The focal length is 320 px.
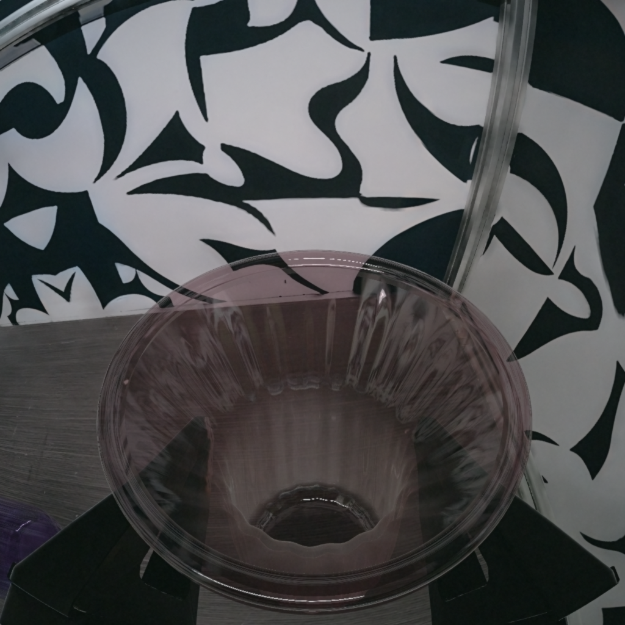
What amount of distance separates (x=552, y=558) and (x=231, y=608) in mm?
253

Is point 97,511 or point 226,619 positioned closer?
point 97,511

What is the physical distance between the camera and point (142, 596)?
45mm

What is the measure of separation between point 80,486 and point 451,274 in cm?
53.8

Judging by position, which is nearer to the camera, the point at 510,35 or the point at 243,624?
the point at 243,624

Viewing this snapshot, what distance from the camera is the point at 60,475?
23.3cm

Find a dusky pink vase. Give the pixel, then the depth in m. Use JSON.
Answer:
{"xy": [404, 426], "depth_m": 0.095}

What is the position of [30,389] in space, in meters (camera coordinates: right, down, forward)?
(-0.373, 0.102, 0.302)

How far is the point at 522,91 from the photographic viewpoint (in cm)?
23.3

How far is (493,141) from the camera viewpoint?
0.924 ft

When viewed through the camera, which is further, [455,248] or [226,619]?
[455,248]

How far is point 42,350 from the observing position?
0.349 m

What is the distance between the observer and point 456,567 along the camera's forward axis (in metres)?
0.071

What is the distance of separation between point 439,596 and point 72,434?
36.7 centimetres

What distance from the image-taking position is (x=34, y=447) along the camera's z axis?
24.9cm

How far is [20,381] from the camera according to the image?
1.011 ft

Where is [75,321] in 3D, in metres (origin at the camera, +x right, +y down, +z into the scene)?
(-0.354, 0.013, 0.391)

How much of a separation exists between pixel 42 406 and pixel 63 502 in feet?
0.441
